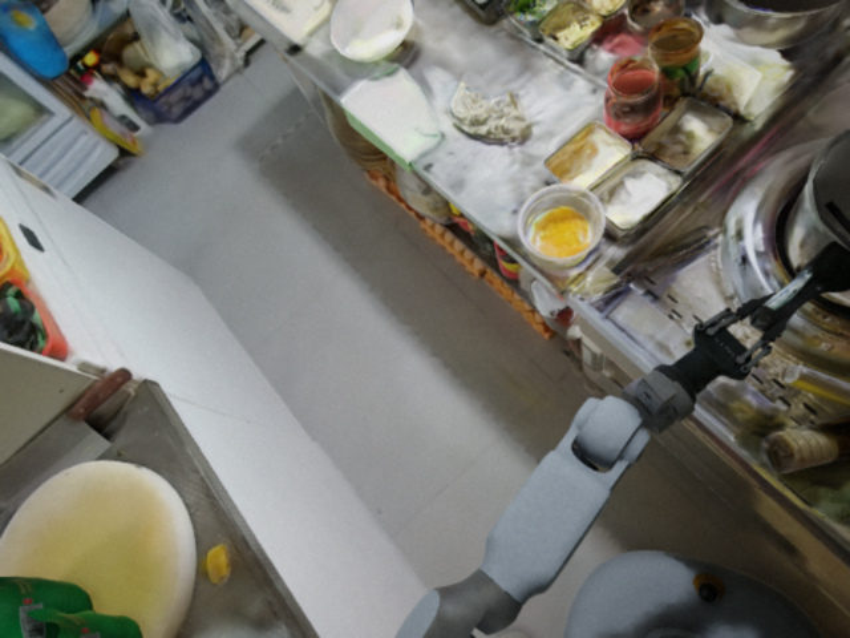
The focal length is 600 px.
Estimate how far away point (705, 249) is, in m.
1.05
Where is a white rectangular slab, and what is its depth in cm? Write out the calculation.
Location: (393, 122)
Opposite edges: (373, 143), (420, 95)
Span in pixels = sqrt((420 - 373)**2 + (143 - 95)**2) = 67 px
Physical span ~ 14.4 cm
Distance from the camera = focal length * physical span / span in pixels = 600 * 14.4 / 67 = 129.0 cm
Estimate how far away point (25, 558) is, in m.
1.04
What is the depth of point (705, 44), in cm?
114.3
